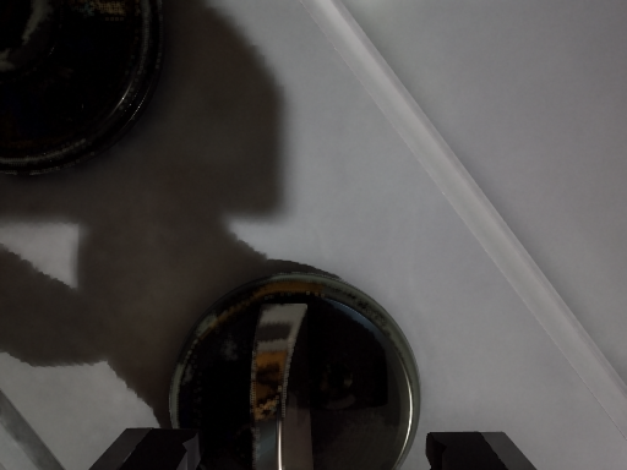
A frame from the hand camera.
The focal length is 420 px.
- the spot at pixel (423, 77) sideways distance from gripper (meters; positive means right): 0.03
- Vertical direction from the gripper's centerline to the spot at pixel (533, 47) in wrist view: up
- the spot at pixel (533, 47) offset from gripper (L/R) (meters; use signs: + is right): 0.06
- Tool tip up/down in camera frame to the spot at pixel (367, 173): up
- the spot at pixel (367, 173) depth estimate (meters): 0.11
